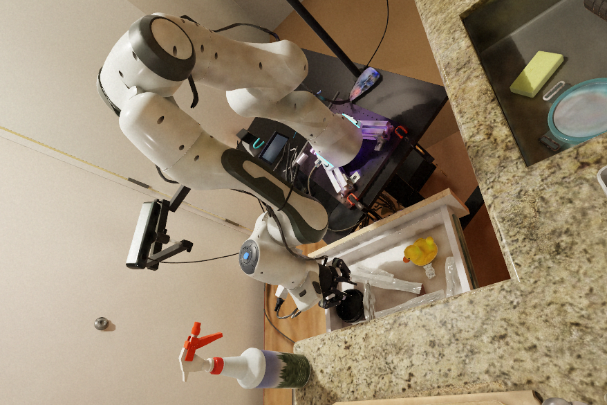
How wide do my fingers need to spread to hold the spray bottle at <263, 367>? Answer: About 8.0 cm
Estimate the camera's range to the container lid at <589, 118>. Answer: About 76.3 cm
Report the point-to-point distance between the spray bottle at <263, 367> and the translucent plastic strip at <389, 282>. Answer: About 38.4 cm
